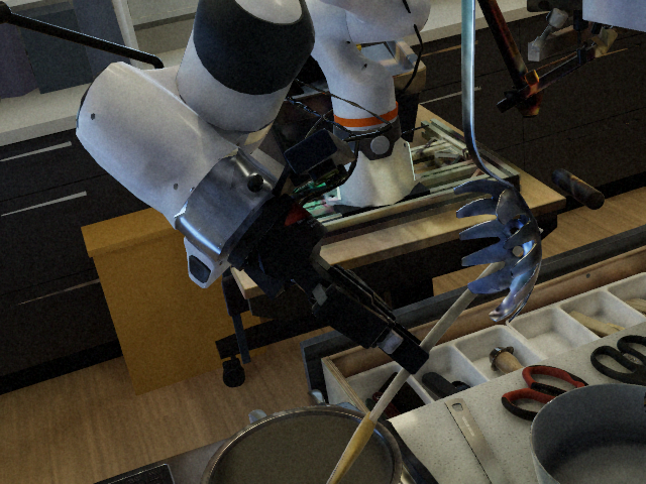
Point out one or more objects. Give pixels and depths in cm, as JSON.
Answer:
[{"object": "red handled shears", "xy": [536, 389], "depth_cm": 91.4}, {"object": "black scissors", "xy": [633, 354], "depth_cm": 95.8}, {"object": "spatula", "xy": [357, 437], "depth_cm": 64.4}, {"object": "hanging pasta server", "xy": [514, 267], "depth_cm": 44.6}]

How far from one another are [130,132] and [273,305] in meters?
0.74

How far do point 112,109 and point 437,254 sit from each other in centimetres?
86.8

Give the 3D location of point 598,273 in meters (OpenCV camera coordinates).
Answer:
(0.456, 0.053, 1.315)

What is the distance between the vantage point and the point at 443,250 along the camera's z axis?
55.39 inches

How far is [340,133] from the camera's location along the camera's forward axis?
1.39m

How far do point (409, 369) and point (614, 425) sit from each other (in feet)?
1.06

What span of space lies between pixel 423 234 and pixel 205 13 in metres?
0.83

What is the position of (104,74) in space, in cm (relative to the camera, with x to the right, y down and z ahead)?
(-17.8, -13.7, 64.4)

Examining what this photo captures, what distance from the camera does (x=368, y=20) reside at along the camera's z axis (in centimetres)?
125.4

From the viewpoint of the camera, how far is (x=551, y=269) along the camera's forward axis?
4.237 ft

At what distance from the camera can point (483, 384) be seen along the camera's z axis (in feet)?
3.15

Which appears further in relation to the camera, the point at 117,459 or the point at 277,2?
the point at 117,459

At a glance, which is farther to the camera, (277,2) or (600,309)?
(600,309)

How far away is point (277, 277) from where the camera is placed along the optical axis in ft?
2.08

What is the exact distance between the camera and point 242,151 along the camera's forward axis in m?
0.66

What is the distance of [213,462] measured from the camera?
69.0cm

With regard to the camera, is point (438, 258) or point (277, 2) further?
point (438, 258)
